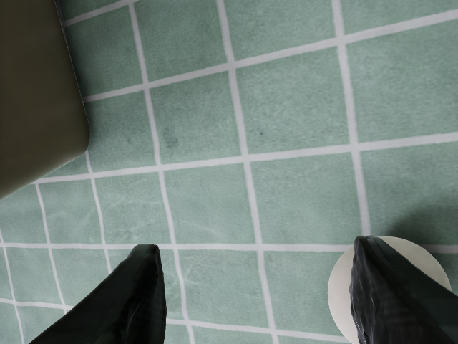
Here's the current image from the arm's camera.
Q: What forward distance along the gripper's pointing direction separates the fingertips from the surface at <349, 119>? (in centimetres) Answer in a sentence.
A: Depth-wise, along the approach, the surface at <349, 119> lies in front of the fingers by 7.1cm.
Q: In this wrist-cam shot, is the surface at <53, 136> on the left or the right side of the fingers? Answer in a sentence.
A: The surface at <53, 136> lies to the gripper's left.
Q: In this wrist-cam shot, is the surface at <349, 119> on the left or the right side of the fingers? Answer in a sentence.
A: Relative to the gripper, the surface at <349, 119> is on the right.
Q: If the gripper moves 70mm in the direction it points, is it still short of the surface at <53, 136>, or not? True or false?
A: true
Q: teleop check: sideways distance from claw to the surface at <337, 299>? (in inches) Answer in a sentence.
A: To line the gripper up with the surface at <337, 299>, it needs to move 1.0in right.
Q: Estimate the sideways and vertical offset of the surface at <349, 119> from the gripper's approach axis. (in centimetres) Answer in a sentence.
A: Aligning the claw with the surface at <349, 119> in gripper coordinates takes 3.5cm right and 1.9cm up.
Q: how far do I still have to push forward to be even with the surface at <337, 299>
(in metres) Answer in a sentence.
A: Only counting the approach direction, the surface at <337, 299> is forward of the fingertip plane by 0.028m.
